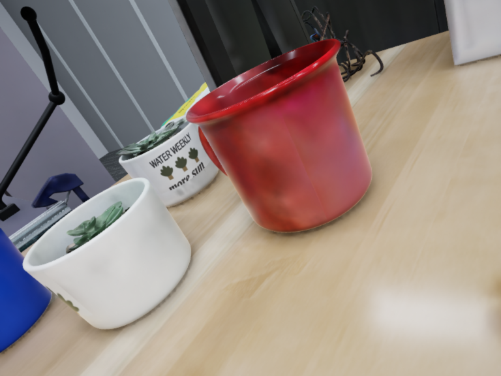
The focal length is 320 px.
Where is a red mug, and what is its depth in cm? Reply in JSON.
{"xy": [261, 113], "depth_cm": 14.0}
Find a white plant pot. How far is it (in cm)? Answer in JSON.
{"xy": [126, 259], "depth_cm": 16.3}
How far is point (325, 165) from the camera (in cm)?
15.5
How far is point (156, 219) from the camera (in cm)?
18.0
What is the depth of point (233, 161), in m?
0.163
